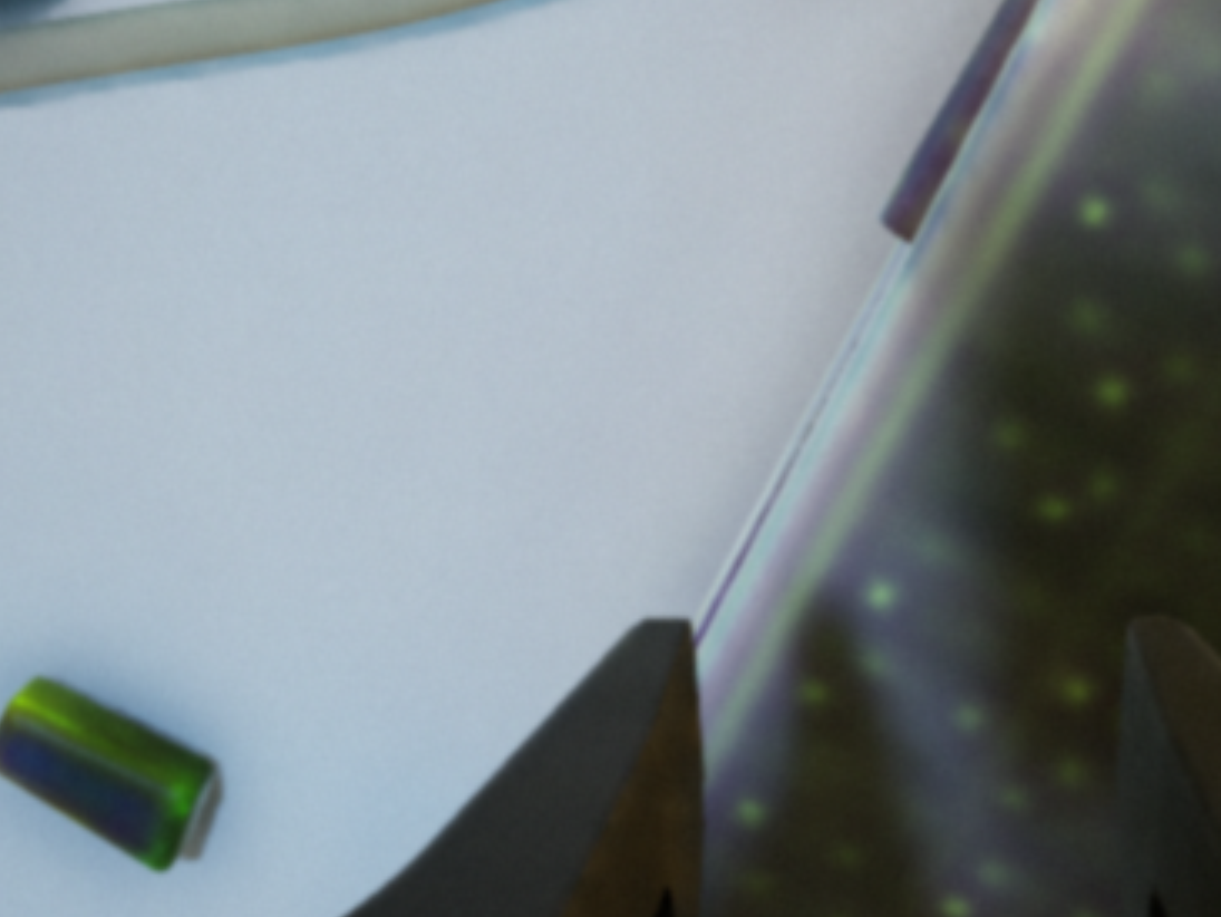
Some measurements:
longest side of the small dark green block: 2 cm
